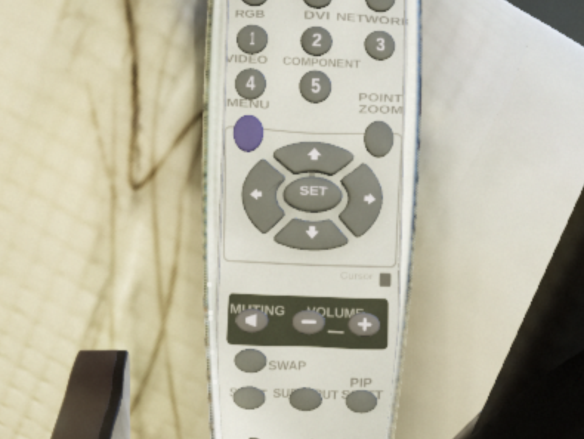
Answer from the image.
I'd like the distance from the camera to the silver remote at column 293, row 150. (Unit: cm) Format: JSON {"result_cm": 24.7}
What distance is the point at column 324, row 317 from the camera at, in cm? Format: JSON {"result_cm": 24.6}
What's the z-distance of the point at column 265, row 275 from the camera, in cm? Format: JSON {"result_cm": 24.6}
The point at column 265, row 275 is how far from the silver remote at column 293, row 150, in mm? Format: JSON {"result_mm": 27}
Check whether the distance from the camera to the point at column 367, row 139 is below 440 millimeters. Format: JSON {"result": true}
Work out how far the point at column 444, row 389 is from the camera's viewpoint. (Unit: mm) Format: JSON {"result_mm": 270}
